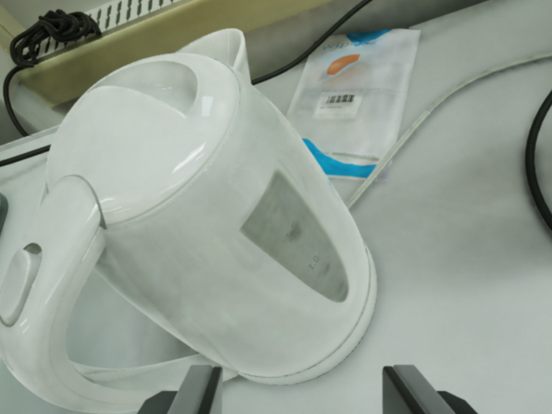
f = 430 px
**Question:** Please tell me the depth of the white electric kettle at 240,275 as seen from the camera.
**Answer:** 20.8 cm

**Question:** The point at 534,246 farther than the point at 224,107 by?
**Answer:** 14.6 cm

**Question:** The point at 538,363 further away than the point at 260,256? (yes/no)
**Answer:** yes

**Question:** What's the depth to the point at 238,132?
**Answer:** 18.7 cm

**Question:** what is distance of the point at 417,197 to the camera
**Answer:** 38.8 cm

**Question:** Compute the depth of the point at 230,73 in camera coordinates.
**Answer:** 20.7 cm

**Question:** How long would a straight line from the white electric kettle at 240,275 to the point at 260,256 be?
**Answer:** 1.3 cm

